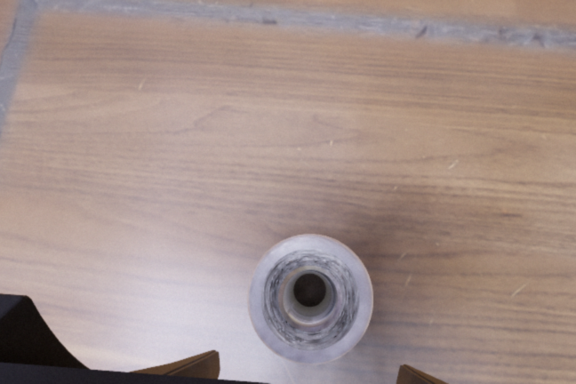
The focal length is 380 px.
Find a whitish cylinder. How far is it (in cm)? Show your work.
Location: (269, 296)
Edges: (310, 232), (310, 365)
Apparent size = 365 - 232 = 133 px
True size ≈ 4.7 cm
Distance = focal length × true size / apparent size = 380 × 4.7 / 133 = 13.4 cm
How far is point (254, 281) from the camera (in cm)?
14.0
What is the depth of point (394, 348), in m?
0.23
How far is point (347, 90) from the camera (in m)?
0.27
